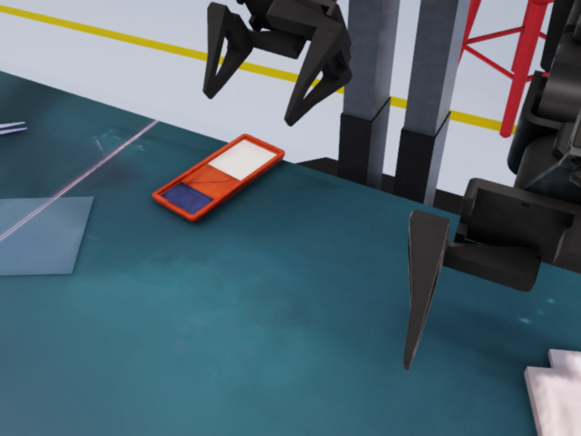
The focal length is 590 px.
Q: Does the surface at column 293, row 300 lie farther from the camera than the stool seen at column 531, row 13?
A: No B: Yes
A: A
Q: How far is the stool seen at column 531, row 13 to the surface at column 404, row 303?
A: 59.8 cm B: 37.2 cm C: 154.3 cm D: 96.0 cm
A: C
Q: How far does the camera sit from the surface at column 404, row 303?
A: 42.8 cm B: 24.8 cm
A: A
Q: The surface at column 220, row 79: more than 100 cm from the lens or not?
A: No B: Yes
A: A
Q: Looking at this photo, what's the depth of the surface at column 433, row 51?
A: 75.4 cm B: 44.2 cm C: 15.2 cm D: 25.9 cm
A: A
